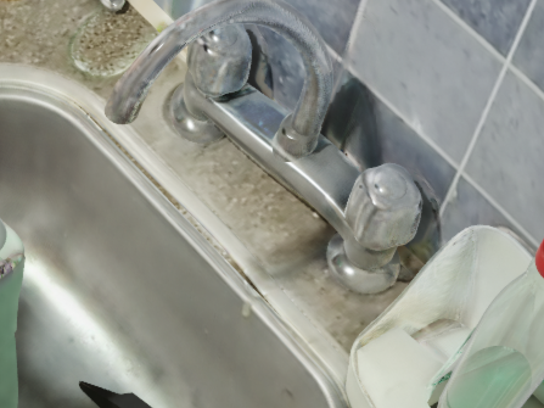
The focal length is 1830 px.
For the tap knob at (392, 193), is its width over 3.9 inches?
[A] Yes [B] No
[B]
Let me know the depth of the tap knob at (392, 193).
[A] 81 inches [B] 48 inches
[B]
